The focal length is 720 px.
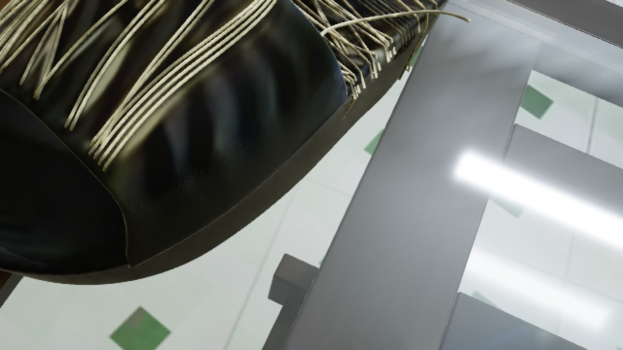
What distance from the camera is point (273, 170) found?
0.221m

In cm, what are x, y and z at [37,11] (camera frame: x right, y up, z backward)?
(-7.7, 4.6, -20.2)

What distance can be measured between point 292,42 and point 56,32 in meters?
0.065

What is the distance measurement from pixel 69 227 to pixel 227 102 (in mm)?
61

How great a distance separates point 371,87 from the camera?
25.8cm

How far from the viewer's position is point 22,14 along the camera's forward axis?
0.671ft

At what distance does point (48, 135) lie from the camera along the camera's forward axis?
23.3cm

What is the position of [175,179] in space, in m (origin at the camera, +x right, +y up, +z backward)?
(-0.037, -0.001, -0.194)

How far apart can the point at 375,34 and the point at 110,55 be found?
0.310 feet

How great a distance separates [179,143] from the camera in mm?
192

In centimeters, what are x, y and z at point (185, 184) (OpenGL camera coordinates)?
(-3.4, -0.3, -19.7)

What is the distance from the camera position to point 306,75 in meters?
0.211

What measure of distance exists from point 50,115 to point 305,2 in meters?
0.109

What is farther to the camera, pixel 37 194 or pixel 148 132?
pixel 37 194

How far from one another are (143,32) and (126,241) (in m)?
0.060

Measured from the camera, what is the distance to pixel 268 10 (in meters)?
0.199

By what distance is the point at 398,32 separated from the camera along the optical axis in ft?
0.815

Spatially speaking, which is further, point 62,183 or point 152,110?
point 62,183

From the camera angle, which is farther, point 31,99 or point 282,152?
point 282,152

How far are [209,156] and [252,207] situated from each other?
0.139ft

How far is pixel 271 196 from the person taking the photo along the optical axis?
0.243m
